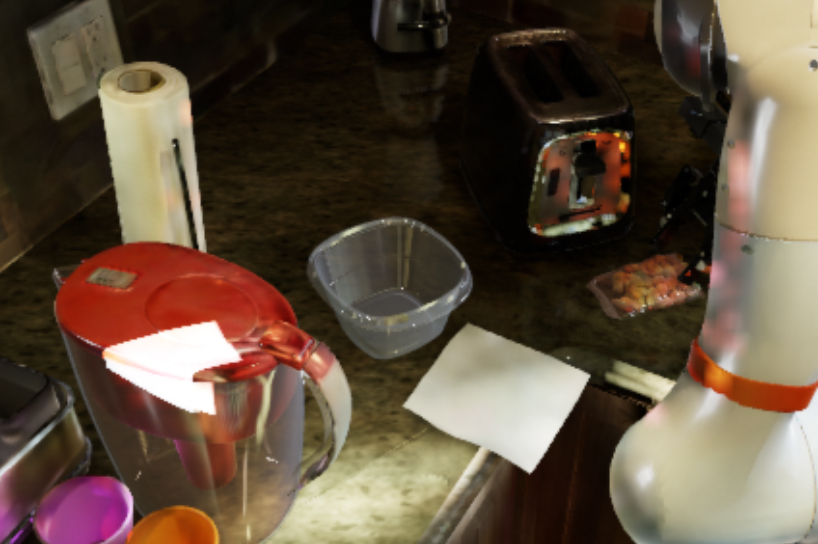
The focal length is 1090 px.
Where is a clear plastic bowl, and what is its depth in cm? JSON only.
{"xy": [400, 247], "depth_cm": 127.9}
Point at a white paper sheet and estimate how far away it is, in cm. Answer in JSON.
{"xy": [527, 400], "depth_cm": 119.3}
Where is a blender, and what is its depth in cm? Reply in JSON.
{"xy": [406, 29], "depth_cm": 162.9}
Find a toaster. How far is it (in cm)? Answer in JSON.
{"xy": [533, 186], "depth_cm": 129.6}
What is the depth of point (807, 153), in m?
0.669
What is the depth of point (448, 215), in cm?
141.5
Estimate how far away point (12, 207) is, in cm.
126.4
